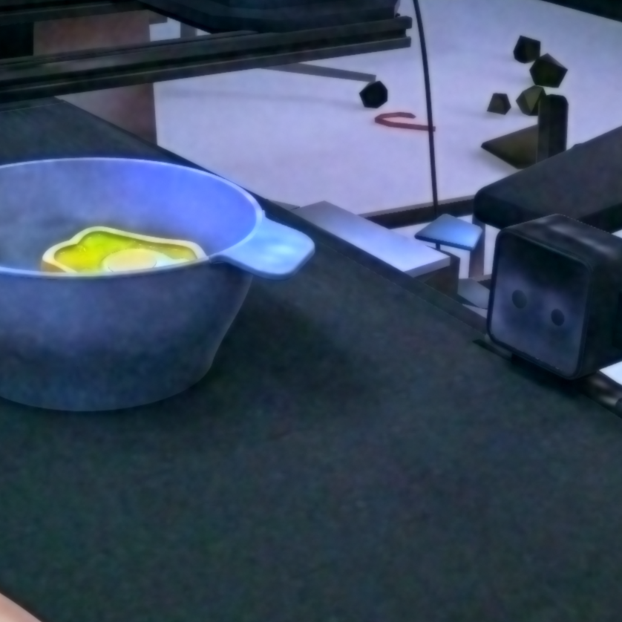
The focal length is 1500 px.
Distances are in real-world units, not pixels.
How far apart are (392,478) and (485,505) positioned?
0.102 feet

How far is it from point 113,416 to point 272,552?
9.6 centimetres

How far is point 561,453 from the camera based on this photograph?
0.484 metres

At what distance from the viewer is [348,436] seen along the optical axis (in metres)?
0.490

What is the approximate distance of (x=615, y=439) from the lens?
0.495m

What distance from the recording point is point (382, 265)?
2.074ft

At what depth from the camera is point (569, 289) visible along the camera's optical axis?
504mm

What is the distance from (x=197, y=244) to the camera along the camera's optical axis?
55.1cm

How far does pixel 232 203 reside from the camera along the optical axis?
546mm

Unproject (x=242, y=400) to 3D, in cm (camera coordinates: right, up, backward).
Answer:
(-2.3, -3.0, -51.1)

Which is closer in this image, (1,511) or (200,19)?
(1,511)

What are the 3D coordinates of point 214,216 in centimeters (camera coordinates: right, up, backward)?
(-3.6, 3.5, -55.6)

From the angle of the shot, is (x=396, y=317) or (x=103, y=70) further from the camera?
(x=103, y=70)

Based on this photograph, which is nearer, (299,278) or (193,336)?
(193,336)

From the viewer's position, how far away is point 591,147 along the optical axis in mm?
1171

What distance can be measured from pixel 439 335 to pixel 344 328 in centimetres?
3.6

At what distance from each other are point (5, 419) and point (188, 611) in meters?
0.124
